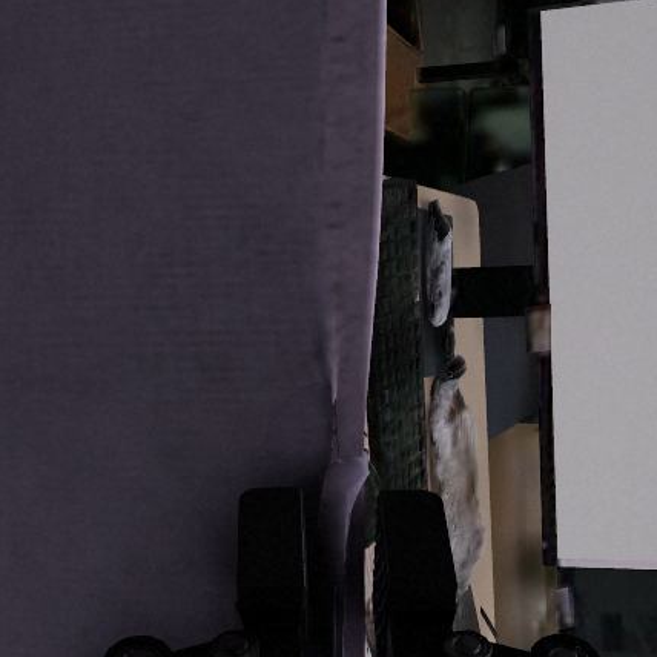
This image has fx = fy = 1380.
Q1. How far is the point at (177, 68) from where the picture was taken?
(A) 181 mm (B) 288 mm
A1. A

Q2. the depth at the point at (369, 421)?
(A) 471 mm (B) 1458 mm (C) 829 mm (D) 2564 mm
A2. B

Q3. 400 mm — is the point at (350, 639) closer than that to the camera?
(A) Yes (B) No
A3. A

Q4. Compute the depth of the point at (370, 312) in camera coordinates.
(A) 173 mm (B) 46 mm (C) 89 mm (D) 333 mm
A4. A

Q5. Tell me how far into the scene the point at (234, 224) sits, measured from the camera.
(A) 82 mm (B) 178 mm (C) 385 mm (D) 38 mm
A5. B

